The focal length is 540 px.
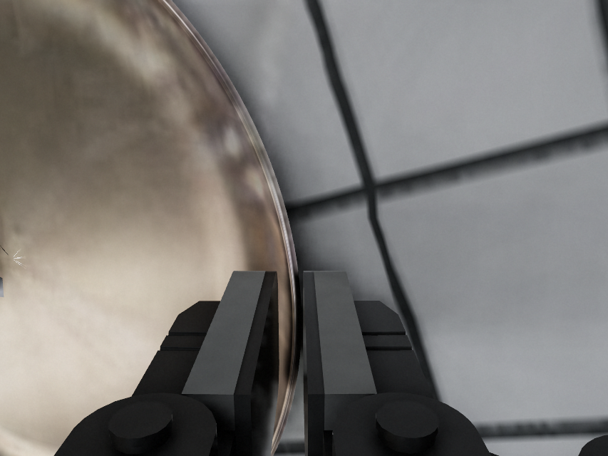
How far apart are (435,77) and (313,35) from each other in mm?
20

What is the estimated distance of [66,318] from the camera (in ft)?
0.383

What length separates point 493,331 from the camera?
0.294 ft

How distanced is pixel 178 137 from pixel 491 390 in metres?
0.070

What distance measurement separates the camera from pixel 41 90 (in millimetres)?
103

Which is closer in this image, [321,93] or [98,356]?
[321,93]

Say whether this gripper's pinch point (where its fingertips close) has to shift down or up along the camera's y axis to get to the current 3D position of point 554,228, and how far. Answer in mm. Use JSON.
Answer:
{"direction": "up", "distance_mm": 18}

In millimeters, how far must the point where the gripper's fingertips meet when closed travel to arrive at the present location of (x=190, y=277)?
29

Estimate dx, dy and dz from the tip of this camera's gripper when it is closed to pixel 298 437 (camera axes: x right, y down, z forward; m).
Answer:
(0.001, 0.023, 0.024)

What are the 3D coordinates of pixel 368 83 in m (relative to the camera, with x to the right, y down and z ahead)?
(0.010, -0.023, 0.085)

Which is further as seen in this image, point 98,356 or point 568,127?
point 98,356

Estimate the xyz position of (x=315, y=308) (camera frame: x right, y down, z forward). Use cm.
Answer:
(0.1, 1.0, 7.0)

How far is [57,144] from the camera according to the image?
0.105 metres

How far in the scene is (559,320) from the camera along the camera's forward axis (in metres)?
0.086

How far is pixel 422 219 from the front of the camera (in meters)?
0.088

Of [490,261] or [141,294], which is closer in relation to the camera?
[490,261]

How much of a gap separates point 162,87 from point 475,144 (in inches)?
2.08

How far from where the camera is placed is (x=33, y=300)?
119 mm

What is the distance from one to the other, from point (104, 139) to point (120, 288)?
0.099 feet

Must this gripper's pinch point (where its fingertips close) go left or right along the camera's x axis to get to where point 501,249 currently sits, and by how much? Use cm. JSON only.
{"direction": "right", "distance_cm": 3.4}

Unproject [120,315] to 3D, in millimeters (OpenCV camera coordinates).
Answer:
(-38, 18, 112)

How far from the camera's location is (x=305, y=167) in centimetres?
9.2

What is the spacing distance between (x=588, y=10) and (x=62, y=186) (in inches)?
3.76

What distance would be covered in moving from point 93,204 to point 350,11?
0.061 m

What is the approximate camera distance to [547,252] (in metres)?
0.084
